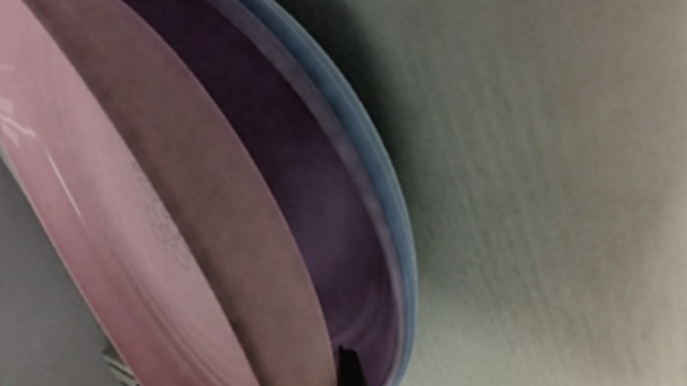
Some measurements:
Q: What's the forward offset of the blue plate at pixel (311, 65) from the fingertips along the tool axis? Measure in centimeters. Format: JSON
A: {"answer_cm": 2.2}
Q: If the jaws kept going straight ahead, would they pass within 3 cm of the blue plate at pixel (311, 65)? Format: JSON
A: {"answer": false}
